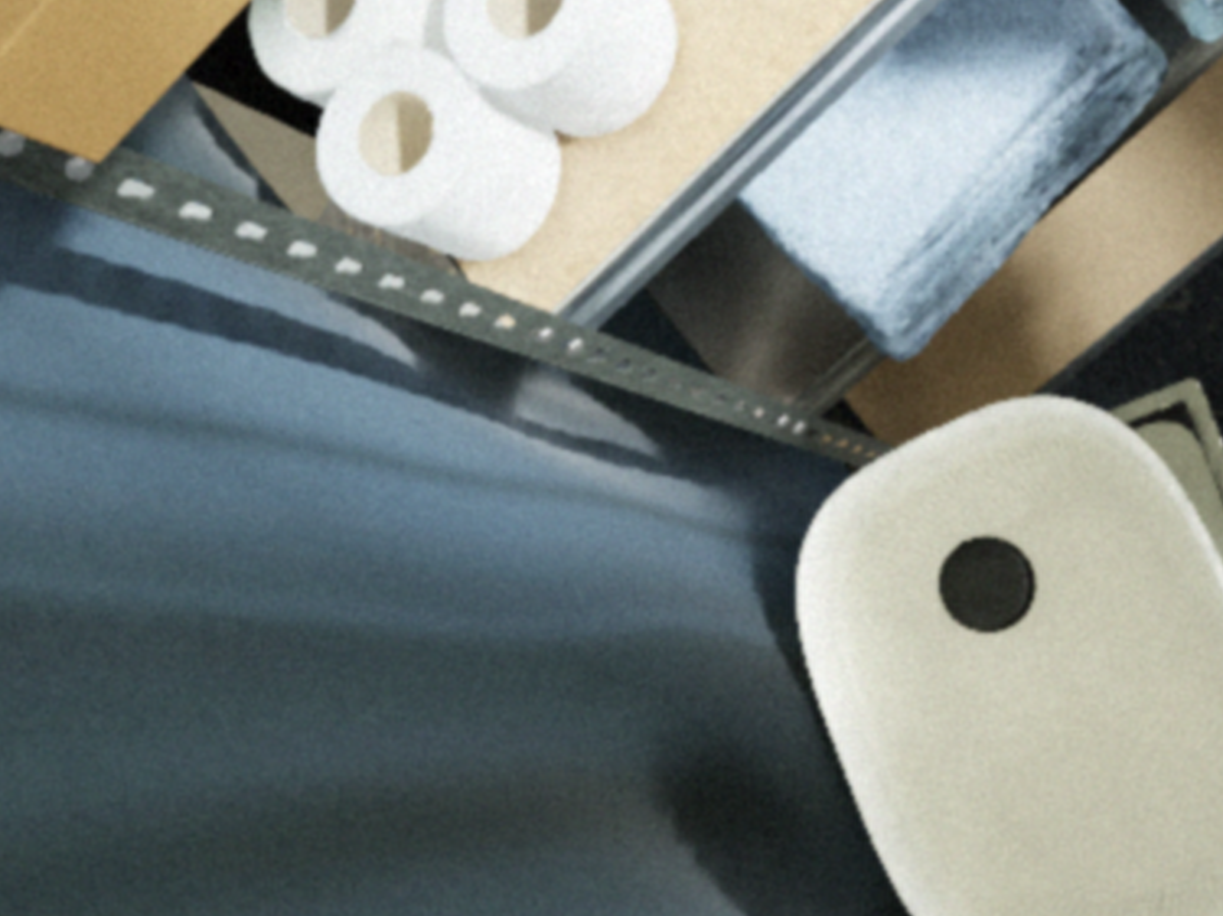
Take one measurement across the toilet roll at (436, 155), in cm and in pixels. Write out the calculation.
True span: about 14.1 cm
Opposite edges: (329, 102), (547, 211)
Span in the image = sqrt((547 - 329)^2 + (211 - 102)^2) = 244 px
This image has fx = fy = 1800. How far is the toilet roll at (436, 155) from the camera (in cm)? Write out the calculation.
Depth = focal length * true span / span in the image = 1800 * 14.1 / 244 = 104.0 cm
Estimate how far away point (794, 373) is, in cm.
142.3
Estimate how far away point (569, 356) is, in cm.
110.4
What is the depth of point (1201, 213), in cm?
172.1
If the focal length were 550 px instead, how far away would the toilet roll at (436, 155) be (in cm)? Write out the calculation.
Depth = focal length * true span / span in the image = 550 * 14.1 / 244 = 31.8 cm
